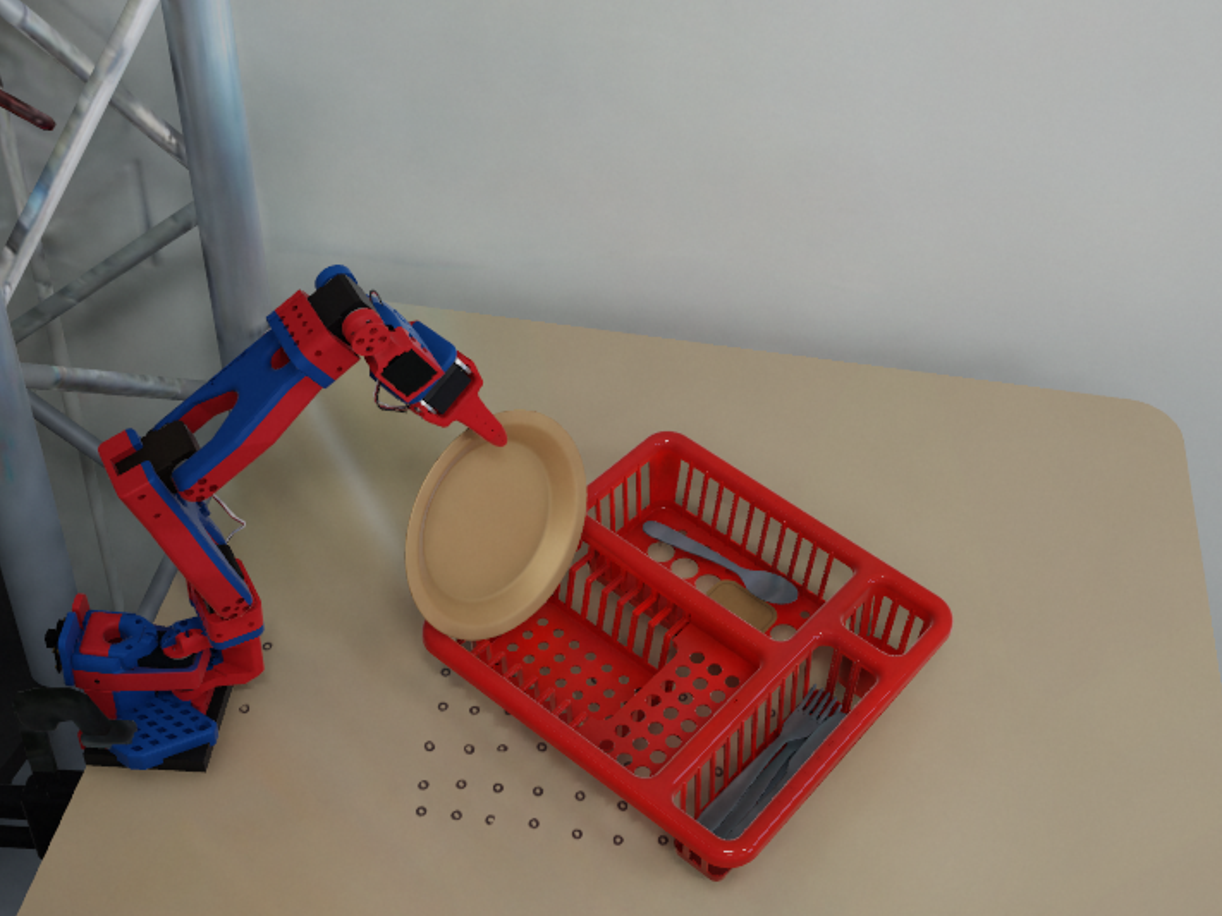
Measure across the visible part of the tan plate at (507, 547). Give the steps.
Actual size ≈ 16.5 cm
Edge pixels: (442, 632), (549, 417)
Size in pixels = sqrt((549 - 442)^2 + (632 - 417)^2) = 240 px
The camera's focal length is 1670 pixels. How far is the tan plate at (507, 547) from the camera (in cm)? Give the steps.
Depth = focal length * actual size / size in pixels = 1670 * 16.5 / 240 = 114.8 cm
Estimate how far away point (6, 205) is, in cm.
156.3
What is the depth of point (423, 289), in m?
1.601
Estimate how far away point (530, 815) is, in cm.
113.7
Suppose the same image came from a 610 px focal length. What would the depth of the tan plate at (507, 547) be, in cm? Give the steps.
Depth = focal length * actual size / size in pixels = 610 * 16.5 / 240 = 41.9 cm
